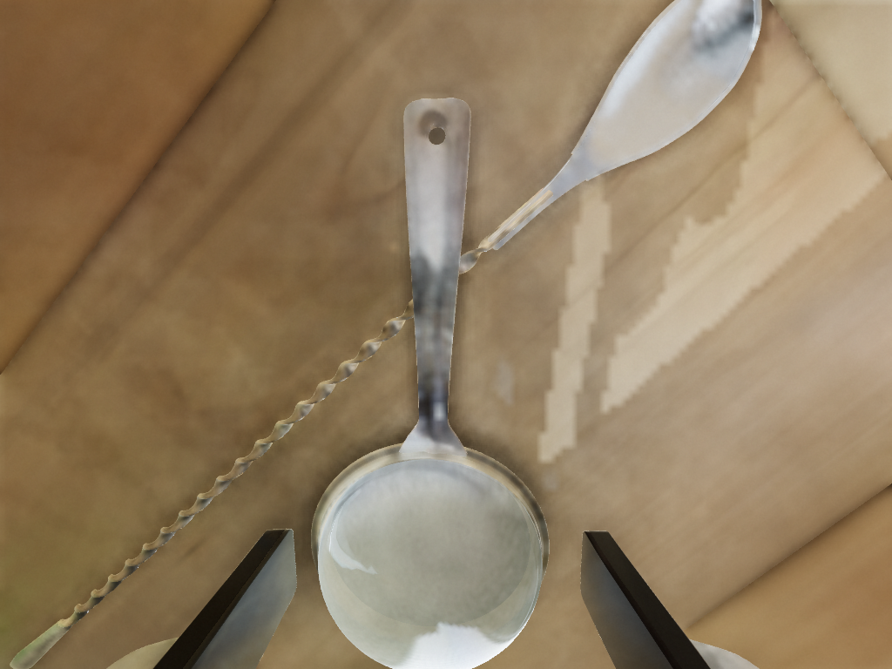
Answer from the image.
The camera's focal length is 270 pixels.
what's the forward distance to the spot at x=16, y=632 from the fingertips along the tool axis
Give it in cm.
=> 0.5 centimeters
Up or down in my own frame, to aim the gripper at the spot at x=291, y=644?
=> Down
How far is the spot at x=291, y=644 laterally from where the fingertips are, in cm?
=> Left: 5.8 centimeters
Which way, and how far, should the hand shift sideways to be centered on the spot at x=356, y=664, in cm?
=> Left: 3.3 centimeters
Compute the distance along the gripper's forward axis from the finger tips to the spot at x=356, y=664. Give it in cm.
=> 0.7 centimeters
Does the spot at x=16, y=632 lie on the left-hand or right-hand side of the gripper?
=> Left
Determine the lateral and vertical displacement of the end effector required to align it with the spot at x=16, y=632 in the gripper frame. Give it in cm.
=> Left: 16.3 centimeters and down: 5.0 centimeters
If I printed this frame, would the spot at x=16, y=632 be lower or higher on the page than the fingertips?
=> Lower
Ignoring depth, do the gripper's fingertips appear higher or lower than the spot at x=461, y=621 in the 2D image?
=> Higher
